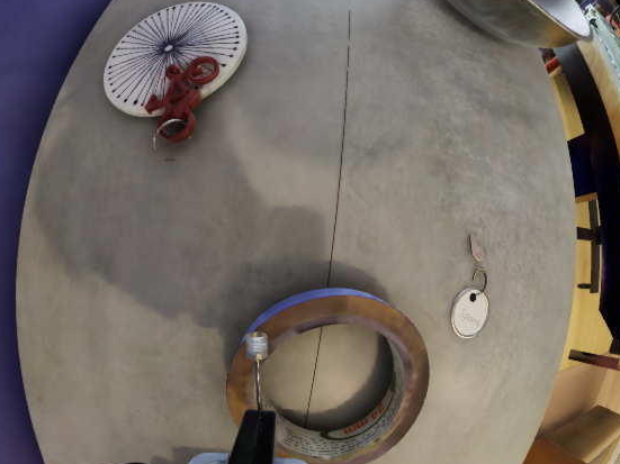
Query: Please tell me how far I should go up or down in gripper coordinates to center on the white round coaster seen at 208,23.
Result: up: 224 mm
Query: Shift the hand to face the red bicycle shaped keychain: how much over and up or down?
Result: left: 42 mm, up: 153 mm
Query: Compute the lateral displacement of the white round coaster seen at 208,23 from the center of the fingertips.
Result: left: 45 mm
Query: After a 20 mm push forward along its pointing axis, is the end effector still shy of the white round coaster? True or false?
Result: true
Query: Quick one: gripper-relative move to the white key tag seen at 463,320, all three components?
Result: right: 113 mm, up: 30 mm, forward: 45 mm
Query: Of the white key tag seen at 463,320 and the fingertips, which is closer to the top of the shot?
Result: the white key tag seen at 463,320
